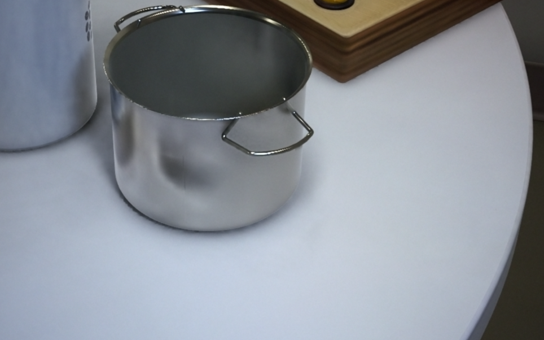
How much depth separates the point at (x=415, y=252) from the point at (x=495, y=321)?
(A) 0.353 metres
(B) 0.591 metres
(C) 0.992 metres
(D) 1.663 metres
(C)

Compute the depth of the steel pot seen at (x=171, y=95) in camera coordinates.
(A) 0.057 metres
(B) 0.124 metres
(C) 0.592 metres
(D) 0.271 metres
(C)

Depth reading at the point at (x=387, y=236)?
(A) 0.834 metres
(B) 0.543 metres
(B)

More than 0.9 metres between the camera and the point at (x=193, y=68)?
(A) No
(B) Yes
(A)

